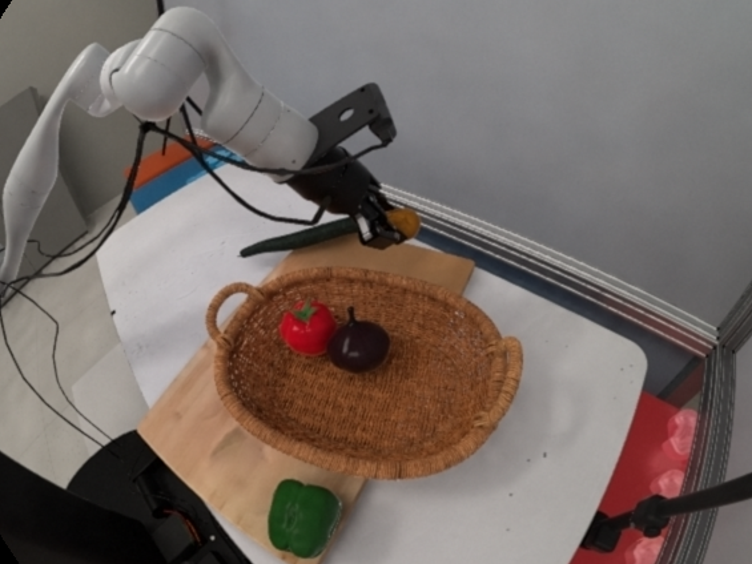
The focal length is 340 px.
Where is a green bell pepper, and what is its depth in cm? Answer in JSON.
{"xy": [301, 528], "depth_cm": 25.3}
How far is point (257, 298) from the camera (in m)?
0.455
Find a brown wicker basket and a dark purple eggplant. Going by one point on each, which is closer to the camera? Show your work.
Brown wicker basket: at (446, 446), depth ≈ 35.3 cm
Dark purple eggplant: at (348, 350), depth ≈ 41.0 cm
Comparison: 35.3 < 41.0
Answer: brown wicker basket
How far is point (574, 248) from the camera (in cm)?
72.8
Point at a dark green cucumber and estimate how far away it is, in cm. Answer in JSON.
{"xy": [261, 248], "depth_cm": 64.0}
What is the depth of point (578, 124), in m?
0.562
